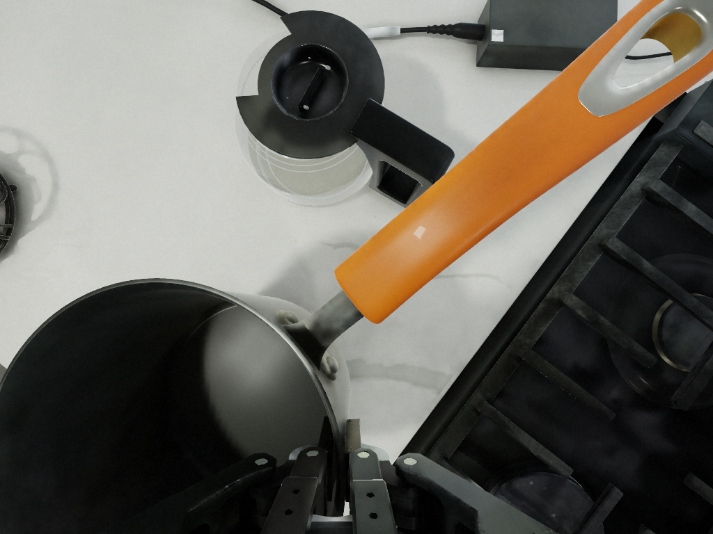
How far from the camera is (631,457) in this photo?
12.32 inches

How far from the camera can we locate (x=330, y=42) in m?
0.209

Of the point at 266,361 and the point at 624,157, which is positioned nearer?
the point at 266,361

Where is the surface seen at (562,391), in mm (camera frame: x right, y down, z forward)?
(198, 119, 315)

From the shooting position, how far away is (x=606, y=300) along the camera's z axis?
0.317 meters

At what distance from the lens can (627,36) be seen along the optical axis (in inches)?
3.60

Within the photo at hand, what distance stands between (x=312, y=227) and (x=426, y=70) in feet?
0.609

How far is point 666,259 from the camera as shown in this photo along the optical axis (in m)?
0.317

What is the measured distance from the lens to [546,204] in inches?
12.17

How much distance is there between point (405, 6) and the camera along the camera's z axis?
1.036 ft

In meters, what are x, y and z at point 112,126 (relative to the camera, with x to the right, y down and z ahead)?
(-0.232, -0.134, 0.312)

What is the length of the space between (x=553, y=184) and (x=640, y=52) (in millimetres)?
353

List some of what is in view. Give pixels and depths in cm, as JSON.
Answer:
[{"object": "black wire coaster holder", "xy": [5, 185], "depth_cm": 30.1}, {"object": "black stove cooktop", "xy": [537, 322], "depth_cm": 28.5}, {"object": "coffee carafe", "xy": [303, 140], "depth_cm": 20.7}]

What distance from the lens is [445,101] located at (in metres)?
0.313

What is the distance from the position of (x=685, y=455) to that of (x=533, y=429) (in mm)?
145

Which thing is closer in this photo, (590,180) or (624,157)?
(590,180)

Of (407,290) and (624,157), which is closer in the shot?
(407,290)

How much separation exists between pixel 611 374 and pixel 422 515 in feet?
0.961
